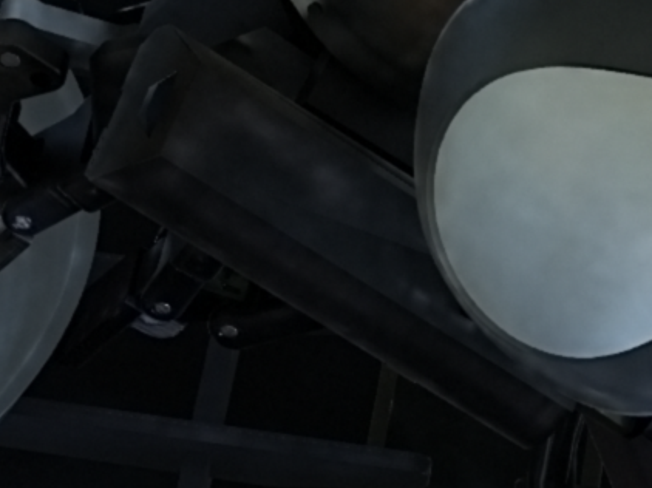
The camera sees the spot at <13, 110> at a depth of 49 in.
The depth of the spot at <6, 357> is 51 in.
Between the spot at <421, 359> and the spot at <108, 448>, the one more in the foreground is the spot at <421, 359>.
